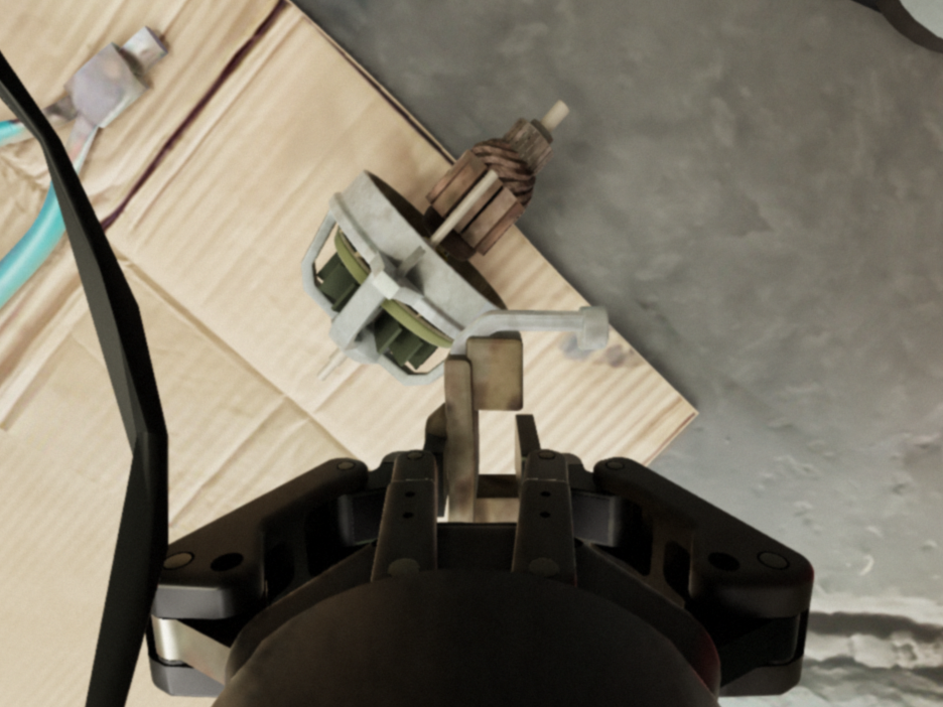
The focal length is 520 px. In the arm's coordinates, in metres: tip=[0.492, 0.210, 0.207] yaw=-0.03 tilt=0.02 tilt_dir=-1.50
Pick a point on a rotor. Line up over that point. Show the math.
Rotor: at (428, 273)
Spot straight below the gripper: (486, 348)
Gap right in the image ≈ -0.024 m
Gap up in the image ≈ 0.058 m
Image right, in the arm's axes = (cos(yaw), sin(yaw)) = (cos(-0.03), sin(-0.03)) = (1.000, -0.030)
Image up, in the arm's axes = (-sin(yaw), cos(yaw)) = (0.030, 1.000)
Move = gap right * image right + gap up * image up = -0.024 * (1.000, -0.030) + 0.058 * (0.030, 1.000) = (-0.022, 0.059) m
Target = tip + move = (0.492, 0.210) + (-0.022, 0.059) = (0.470, 0.269) m
Length of the move = sqrt((-0.022)^2 + 0.059^2) = 0.063 m
Lined up before the move (within 0.02 m)? 0.063 >= 0.02, so no
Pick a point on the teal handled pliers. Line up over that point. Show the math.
Teal handled pliers: at (114, 75)
Spot straight below the gripper: (486, 348)
Gap right in the image ≈ -0.207 m
Gap up in the image ≈ 0.159 m
Image right, in the arm's axes = (cos(yaw), sin(yaw)) = (cos(-0.03), sin(-0.03)) = (1.000, -0.030)
Image up, in the arm's axes = (-sin(yaw), cos(yaw)) = (0.030, 1.000)
Move = gap right * image right + gap up * image up = -0.207 * (1.000, -0.030) + 0.159 * (0.030, 1.000) = (-0.202, 0.165) m
Target = tip + move = (0.492, 0.210) + (-0.202, 0.165) = (0.290, 0.375) m
Length of the move = sqrt((-0.202)^2 + 0.165^2) = 0.261 m
Lined up before the move (within 0.02 m)? 0.261 >= 0.02, so no
